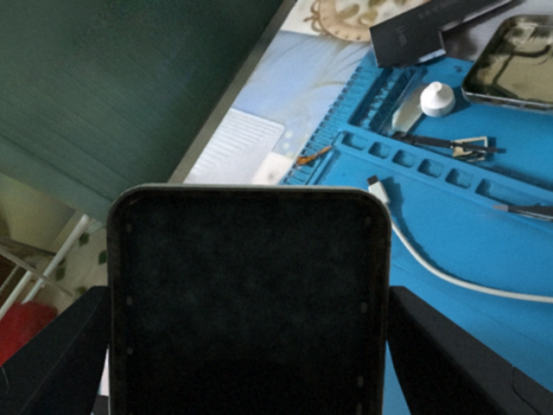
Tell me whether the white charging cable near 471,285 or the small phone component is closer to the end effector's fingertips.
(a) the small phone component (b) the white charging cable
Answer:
b
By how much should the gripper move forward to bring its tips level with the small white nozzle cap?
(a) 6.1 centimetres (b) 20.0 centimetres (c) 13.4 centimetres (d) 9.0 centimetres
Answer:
b
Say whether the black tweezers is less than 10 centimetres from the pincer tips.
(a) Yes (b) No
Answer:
b
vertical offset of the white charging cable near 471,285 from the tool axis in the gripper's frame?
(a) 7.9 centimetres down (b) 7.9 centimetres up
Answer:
a
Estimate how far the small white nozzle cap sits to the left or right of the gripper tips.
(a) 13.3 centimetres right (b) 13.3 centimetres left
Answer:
a
